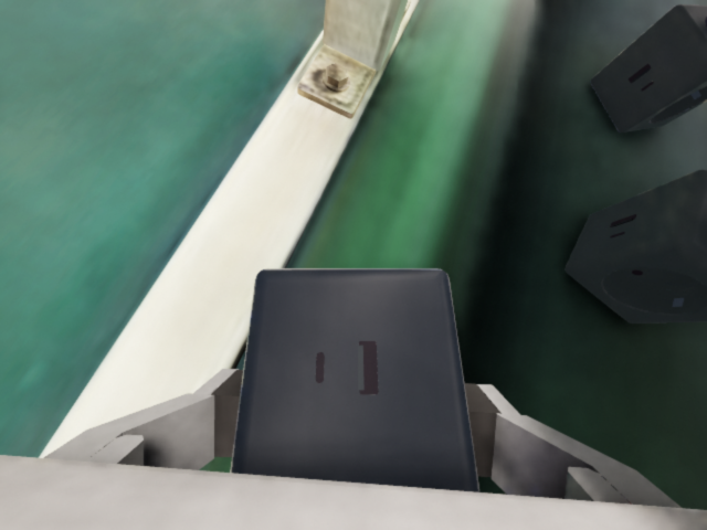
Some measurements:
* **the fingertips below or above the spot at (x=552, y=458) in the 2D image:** Above.
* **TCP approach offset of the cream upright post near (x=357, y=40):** 0.084 m.
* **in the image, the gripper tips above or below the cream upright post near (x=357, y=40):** Below.
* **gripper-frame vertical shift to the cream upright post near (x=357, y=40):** Up 0.180 m.
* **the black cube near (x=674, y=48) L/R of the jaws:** Right.
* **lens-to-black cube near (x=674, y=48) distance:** 0.176 m.
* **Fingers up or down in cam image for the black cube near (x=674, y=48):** Up.
